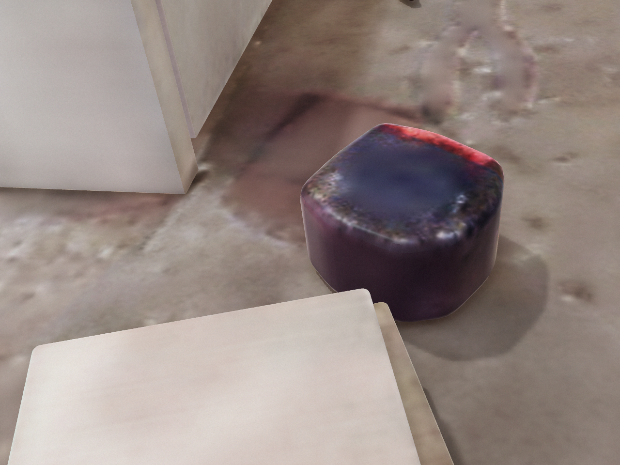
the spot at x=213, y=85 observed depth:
31.3 centimeters.
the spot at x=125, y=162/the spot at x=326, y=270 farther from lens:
The spot at x=125, y=162.
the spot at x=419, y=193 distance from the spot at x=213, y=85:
13.4 centimeters.
